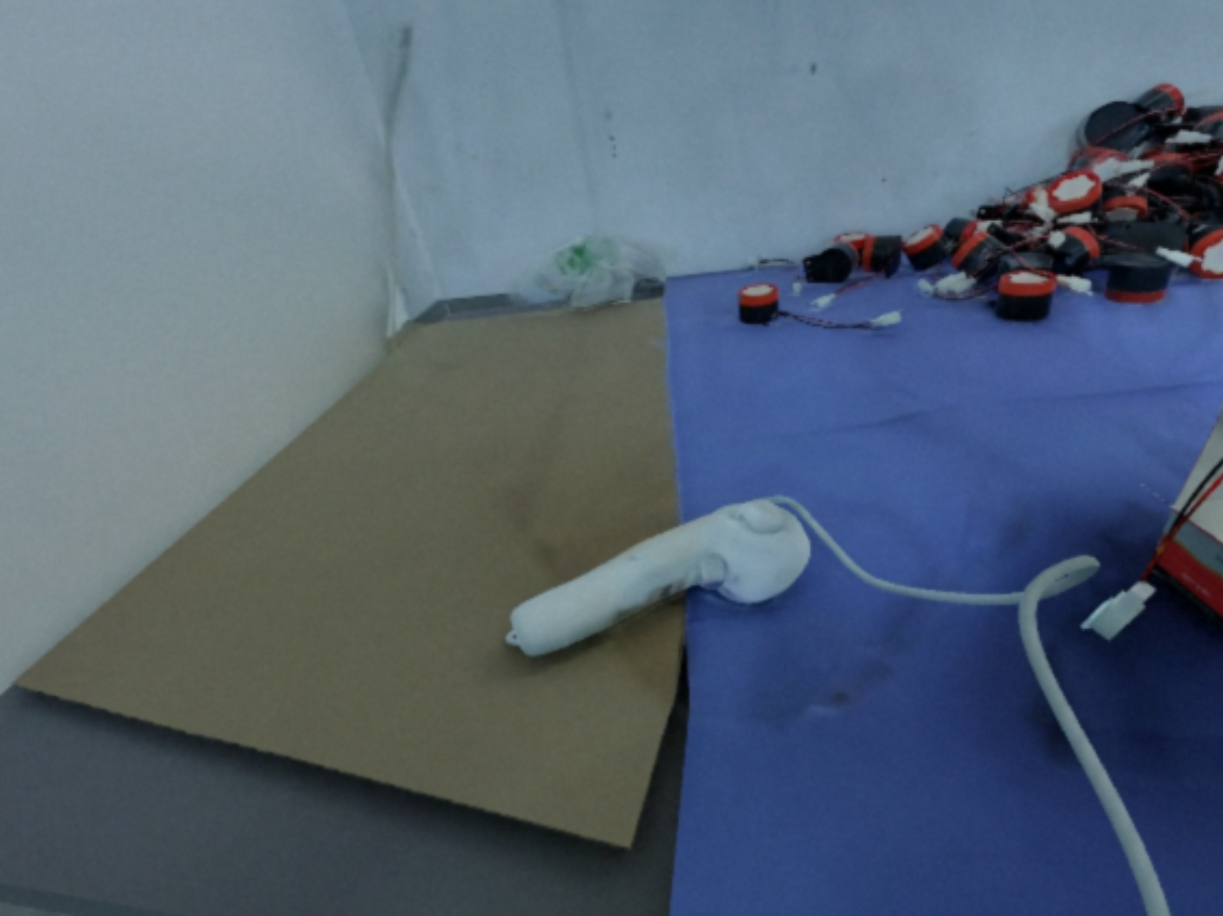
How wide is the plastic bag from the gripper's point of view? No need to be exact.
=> about 0.10 meters
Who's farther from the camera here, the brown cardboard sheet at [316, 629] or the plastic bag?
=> the plastic bag
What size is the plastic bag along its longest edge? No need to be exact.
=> about 0.19 meters
